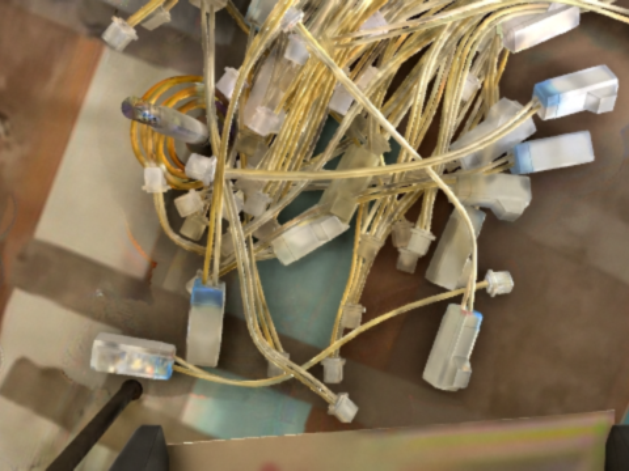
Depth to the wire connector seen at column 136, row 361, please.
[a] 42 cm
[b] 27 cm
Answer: b
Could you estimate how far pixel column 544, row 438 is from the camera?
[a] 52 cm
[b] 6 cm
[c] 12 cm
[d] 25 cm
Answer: c
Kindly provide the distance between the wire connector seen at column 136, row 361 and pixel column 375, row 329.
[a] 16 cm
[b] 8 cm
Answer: b
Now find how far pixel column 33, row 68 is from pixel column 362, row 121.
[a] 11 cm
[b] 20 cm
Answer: a
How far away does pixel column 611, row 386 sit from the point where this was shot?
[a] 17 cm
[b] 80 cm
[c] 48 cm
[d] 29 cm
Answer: d
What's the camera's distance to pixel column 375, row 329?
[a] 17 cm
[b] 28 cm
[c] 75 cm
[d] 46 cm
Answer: b
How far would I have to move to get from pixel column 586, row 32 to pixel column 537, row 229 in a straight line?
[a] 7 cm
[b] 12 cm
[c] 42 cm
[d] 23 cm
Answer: a
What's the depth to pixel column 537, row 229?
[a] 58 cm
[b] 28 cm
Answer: b
